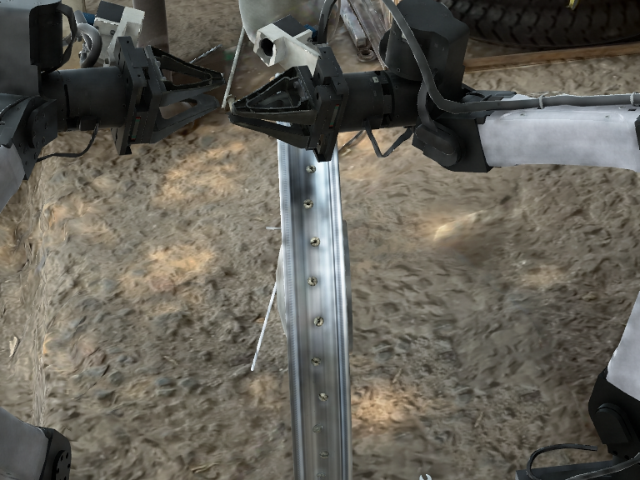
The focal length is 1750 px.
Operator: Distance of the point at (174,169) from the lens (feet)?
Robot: Roughly 8.7 feet from the viewpoint.
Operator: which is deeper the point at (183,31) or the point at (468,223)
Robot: My answer is the point at (183,31).
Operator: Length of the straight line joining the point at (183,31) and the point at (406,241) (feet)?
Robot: Straight line: 2.4 feet.
